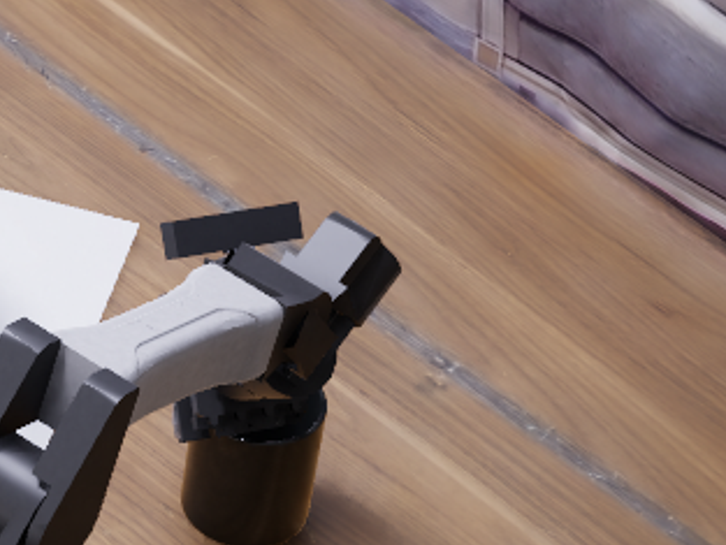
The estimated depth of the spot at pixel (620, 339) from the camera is 3.43 metres.
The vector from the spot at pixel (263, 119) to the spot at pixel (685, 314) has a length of 0.37 metres.
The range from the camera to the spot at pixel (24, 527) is 2.73 metres.
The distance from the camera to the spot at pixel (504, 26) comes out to 3.60 metres.
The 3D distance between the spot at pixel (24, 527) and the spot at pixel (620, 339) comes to 0.81 metres.
